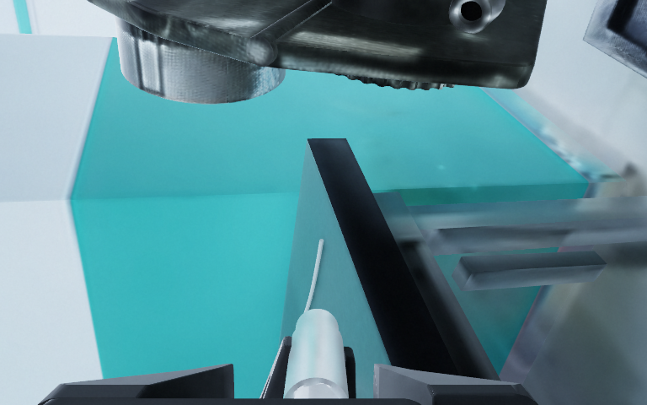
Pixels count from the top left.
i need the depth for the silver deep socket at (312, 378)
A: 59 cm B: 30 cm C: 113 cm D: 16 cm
D
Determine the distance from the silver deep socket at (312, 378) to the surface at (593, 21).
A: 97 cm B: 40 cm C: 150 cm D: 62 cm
A
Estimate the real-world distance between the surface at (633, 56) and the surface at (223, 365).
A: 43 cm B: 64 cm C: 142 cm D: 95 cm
D
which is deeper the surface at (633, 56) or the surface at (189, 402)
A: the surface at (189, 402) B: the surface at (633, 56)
B
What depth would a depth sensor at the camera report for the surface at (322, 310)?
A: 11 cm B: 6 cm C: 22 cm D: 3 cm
C
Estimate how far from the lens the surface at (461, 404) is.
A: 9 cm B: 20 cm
A
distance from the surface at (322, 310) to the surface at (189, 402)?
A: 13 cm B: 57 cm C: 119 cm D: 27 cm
A
